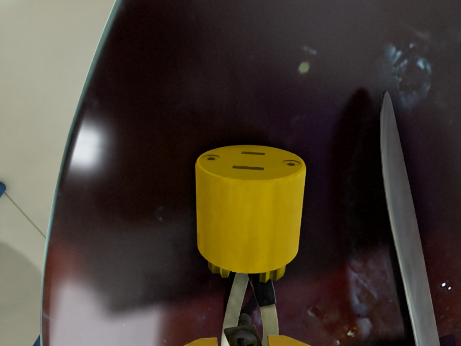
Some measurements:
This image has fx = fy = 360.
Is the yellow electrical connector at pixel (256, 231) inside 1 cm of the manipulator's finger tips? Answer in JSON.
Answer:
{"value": false}
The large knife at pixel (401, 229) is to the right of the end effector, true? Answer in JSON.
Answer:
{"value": true}
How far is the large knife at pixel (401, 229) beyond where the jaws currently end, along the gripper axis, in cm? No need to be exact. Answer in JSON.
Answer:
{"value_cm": 4}
